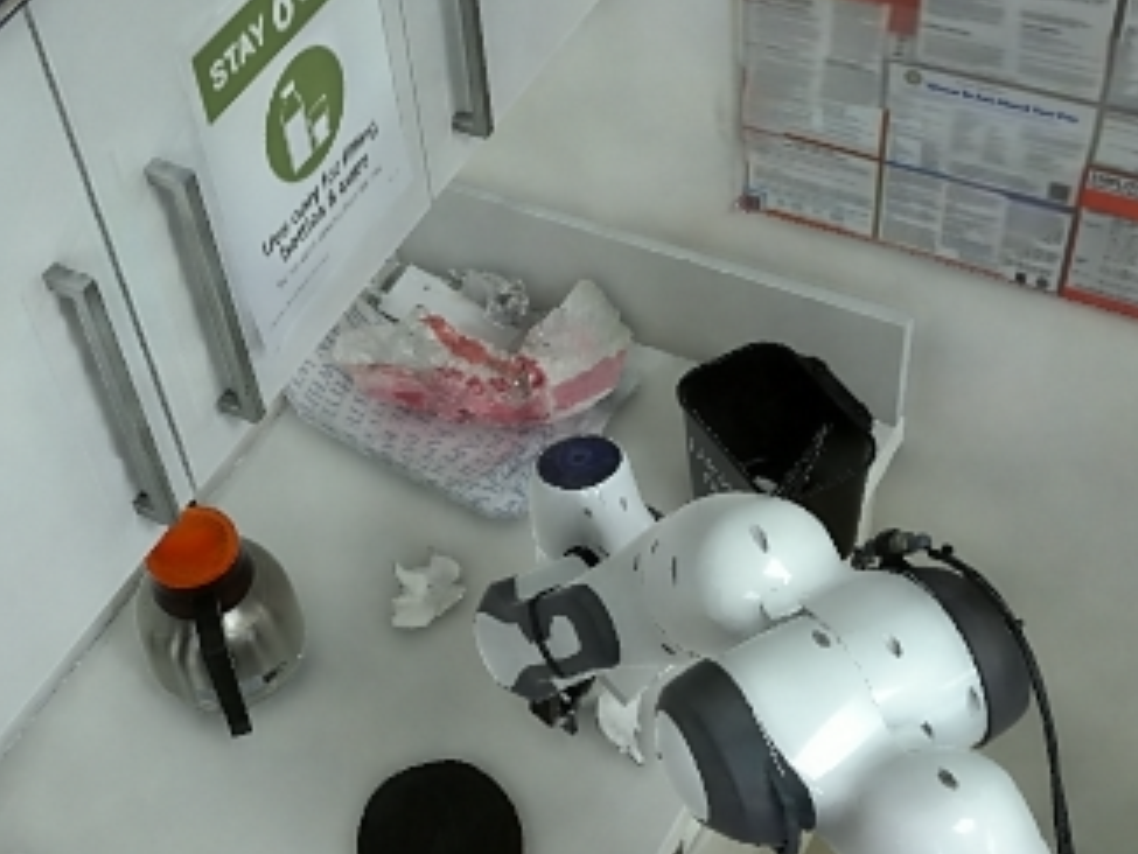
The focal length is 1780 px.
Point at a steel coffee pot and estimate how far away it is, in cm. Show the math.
Pixel: (215, 621)
Opposite edges: (151, 670), (304, 611)
Size in the image = sqrt((304 - 151)**2 + (670 - 611)**2) = 164 px
True size ~ 15.8 cm
Depth = focal length * true size / size in the image = 1780 * 15.8 / 164 = 171.5 cm
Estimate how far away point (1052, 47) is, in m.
1.46
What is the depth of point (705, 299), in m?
1.88
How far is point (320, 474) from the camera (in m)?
1.94
